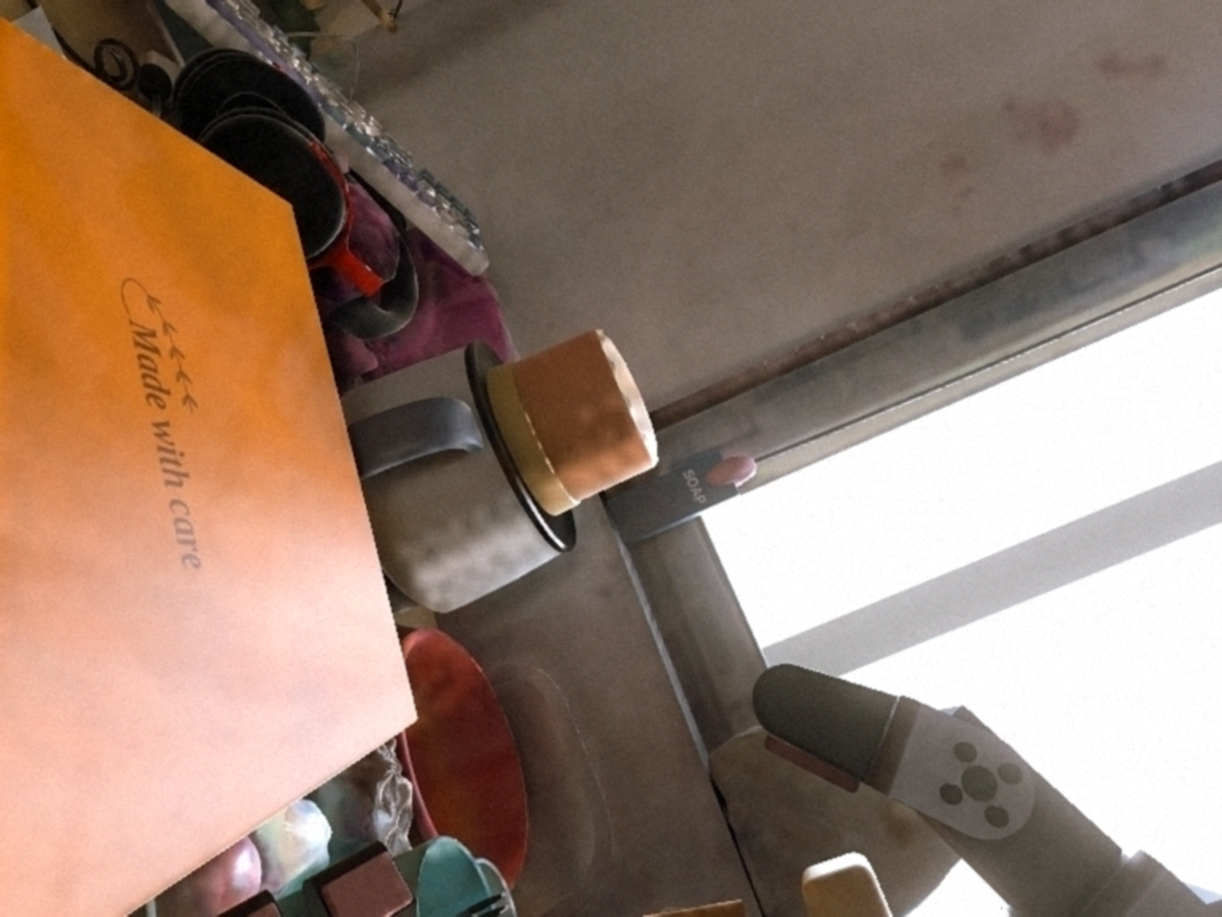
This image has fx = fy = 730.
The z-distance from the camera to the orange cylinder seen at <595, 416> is 47.9 cm.
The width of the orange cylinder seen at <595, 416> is 7.6 cm.
